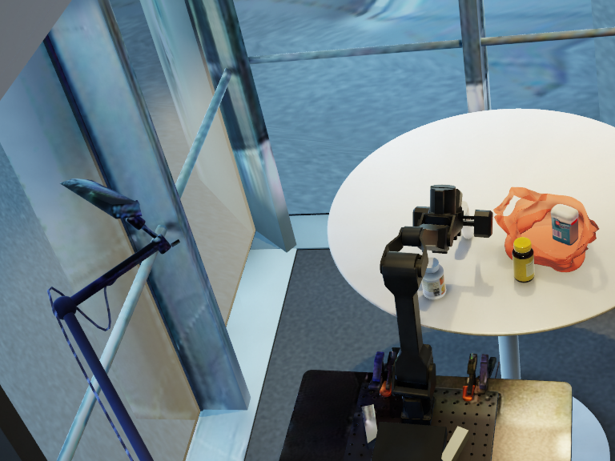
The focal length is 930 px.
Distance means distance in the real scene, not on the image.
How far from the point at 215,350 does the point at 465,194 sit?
1.153m

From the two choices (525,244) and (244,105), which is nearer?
(525,244)

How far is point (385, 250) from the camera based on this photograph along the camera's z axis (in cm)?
182.4

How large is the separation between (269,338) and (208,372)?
0.425 metres

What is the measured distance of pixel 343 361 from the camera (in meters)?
3.527

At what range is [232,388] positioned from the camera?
3.349m

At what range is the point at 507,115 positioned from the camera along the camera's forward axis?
2.738 m

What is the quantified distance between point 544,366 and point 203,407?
1.249 m

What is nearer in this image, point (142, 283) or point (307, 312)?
point (142, 283)

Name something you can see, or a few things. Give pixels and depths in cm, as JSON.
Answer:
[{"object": "white pill bottle", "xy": [436, 282], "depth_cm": 218.1}]

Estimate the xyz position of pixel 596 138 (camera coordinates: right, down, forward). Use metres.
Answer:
(0.801, -0.254, 2.574)

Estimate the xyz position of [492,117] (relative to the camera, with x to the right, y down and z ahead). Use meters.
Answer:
(0.545, -0.335, 2.746)

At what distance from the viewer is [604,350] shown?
10.945 ft

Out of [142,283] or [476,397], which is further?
[142,283]

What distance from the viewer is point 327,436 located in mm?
2031

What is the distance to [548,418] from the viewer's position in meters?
1.957

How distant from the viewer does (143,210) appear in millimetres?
2819

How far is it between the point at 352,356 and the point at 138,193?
1.174 meters
